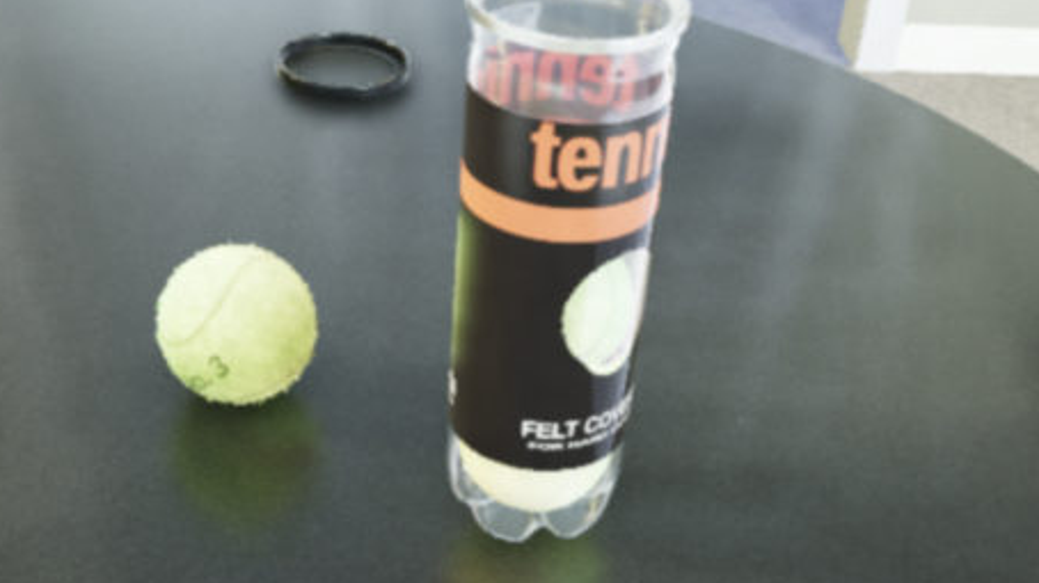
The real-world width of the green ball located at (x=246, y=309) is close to 0.069 m.
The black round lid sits 1.003 m from the camera.
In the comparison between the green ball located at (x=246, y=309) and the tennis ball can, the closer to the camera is the tennis ball can.
